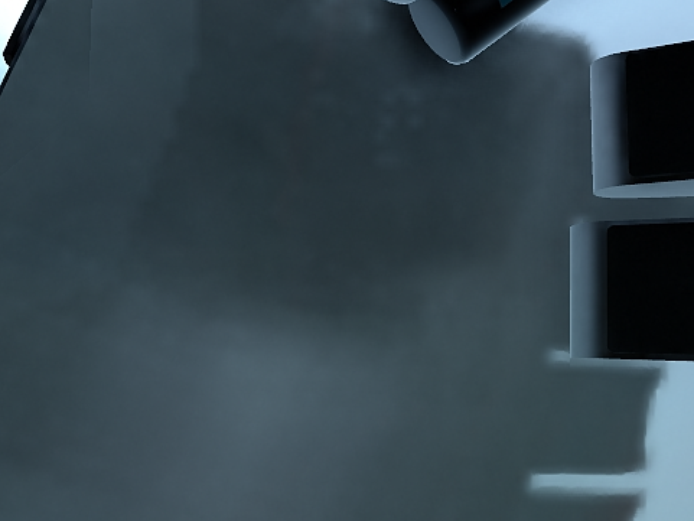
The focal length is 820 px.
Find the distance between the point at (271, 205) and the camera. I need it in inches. 6.3 inches
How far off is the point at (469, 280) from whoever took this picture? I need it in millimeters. 177 millimeters
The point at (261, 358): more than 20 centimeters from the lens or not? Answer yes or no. no
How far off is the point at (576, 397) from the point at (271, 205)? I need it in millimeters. 87 millimeters
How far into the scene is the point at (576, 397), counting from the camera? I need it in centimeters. 19.2 centimeters
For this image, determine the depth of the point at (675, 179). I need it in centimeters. 12.9 centimeters
